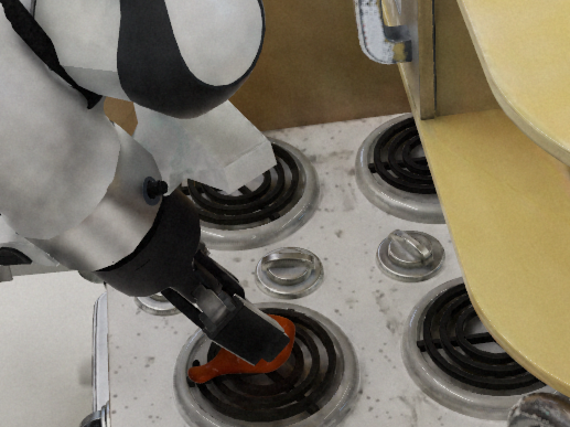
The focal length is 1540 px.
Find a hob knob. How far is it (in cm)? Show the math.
Position in the image: (299, 265)
Endpoints: (261, 267), (315, 267)
Apparent size = 315 - 261 = 54 px
Real size ≈ 4.1 cm
Distance from the camera = focal length × real size / apparent size = 1540 × 4.1 / 54 = 116.9 cm
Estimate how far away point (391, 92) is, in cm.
133.3
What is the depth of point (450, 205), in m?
0.880
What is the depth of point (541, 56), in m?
0.697
